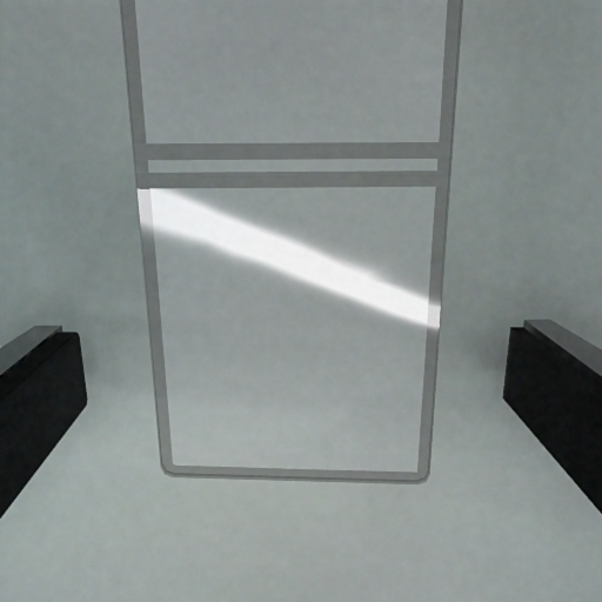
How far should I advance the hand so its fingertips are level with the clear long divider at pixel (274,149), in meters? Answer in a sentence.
That'd be 0.006 m.
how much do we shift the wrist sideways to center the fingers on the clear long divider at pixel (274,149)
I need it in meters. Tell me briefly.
Roughly 0.003 m to the left.
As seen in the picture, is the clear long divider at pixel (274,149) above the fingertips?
Yes.
